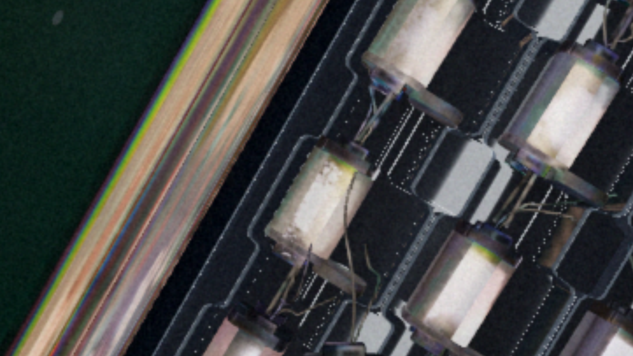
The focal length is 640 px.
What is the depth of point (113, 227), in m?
0.254
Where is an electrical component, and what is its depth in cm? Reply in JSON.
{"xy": [300, 206], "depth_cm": 22.5}
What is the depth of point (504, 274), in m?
0.220
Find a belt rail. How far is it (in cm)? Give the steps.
Pixel: (202, 100)
Edge pixels: (110, 168), (201, 220)
Apparent size = √((201 − 110)² + (220 − 168)²) = 105 px
True size ≈ 4.2 cm
Distance = focal length × true size / apparent size = 640 × 4.2 / 105 = 25.6 cm
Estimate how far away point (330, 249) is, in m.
0.226
